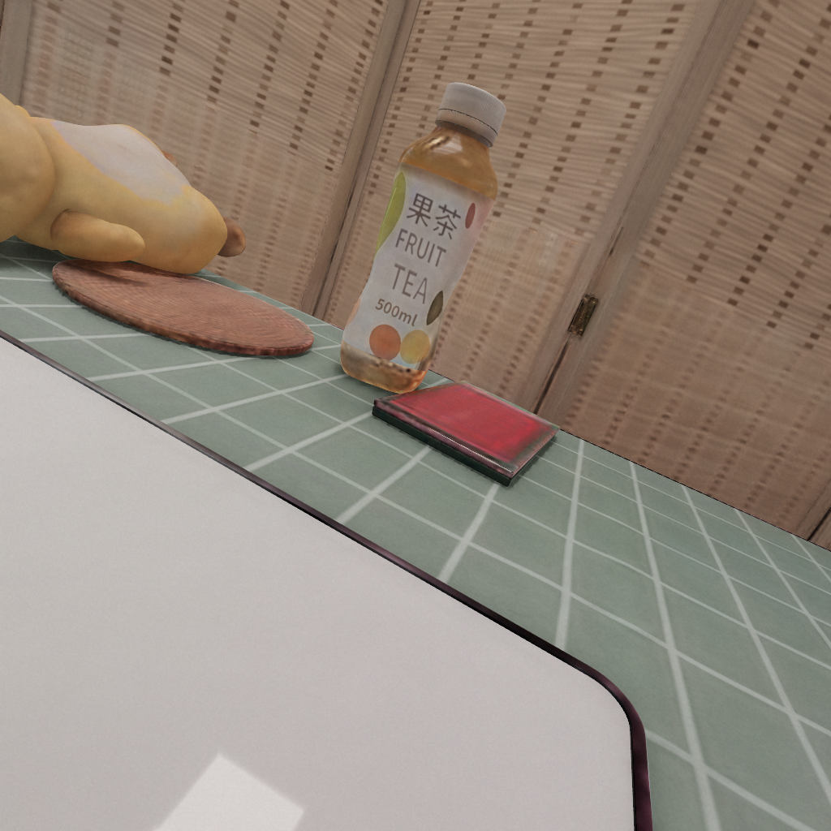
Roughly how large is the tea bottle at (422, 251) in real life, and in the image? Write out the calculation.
Real size ≈ 15.1 cm
Opposite edges: (378, 386), (462, 133)
Size in pixels = √((462 − 378)² + (386 − 133)²) = 267 px
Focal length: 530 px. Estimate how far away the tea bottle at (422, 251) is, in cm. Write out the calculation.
Distance = focal length × real size / size in pixels = 530 × 15.1 / 267 = 30.0 cm
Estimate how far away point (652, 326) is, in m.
0.683
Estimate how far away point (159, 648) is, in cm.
10.0
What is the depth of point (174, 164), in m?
0.439
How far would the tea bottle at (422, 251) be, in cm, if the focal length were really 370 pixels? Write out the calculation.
Distance = focal length × real size / size in pixels = 370 × 15.1 / 267 = 20.9 cm
